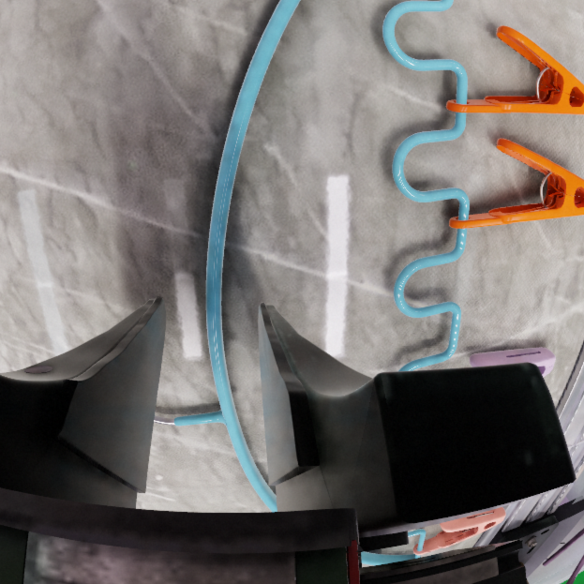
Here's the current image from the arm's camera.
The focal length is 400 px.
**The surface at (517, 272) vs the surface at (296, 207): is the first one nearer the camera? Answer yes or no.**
no

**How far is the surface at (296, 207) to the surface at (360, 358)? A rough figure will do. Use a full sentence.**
Between the surface at (296, 207) and the surface at (360, 358), the distance is 7 cm.

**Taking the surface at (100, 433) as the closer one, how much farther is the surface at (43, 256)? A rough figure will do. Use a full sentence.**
The surface at (43, 256) is farther from the camera than the surface at (100, 433) by 7 cm.

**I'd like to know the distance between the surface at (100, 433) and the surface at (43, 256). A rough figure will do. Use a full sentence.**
The estimated distance from the surface at (43, 256) to the surface at (100, 433) is 10 cm.

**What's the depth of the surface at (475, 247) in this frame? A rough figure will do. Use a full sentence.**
The depth at the surface at (475, 247) is 16 cm.

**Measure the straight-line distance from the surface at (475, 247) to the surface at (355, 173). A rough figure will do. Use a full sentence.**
Going straight from the surface at (475, 247) to the surface at (355, 173) covers 6 cm.

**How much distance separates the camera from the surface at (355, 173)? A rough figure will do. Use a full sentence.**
The distance from the camera to the surface at (355, 173) comes out to 14 cm.

